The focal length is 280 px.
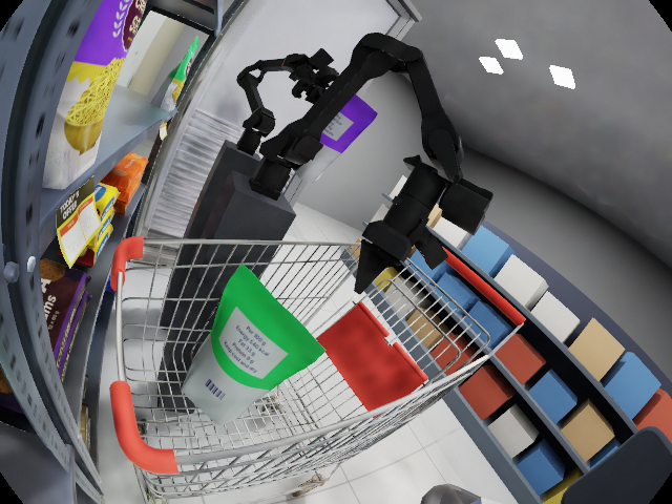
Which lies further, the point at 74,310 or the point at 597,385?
the point at 597,385

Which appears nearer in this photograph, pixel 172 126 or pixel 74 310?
pixel 74 310

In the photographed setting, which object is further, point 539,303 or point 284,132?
point 539,303

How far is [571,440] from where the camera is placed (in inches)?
39.99

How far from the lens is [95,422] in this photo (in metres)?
0.462

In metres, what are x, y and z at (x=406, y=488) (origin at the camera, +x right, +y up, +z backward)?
(0.341, -1.138, -0.956)

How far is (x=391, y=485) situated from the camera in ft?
3.104

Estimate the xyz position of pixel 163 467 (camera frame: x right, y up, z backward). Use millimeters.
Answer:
(-129, -161, -133)

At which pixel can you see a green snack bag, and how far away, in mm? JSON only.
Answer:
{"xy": [256, 358], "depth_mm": 422}

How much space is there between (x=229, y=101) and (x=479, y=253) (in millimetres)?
2026

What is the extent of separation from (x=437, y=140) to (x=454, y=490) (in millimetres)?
878

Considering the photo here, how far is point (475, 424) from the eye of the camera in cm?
154.5

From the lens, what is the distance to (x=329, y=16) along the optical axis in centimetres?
106.9

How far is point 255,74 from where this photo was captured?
1.100 metres

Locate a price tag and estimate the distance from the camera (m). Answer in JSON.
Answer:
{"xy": [69, 221], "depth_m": 0.185}

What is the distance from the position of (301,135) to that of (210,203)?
532mm

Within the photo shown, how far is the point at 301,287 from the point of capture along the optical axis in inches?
85.60

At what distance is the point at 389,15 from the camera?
1.207 metres

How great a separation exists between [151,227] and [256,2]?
1.230m

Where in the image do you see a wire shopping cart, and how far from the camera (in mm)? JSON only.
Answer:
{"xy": [352, 344], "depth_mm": 660}
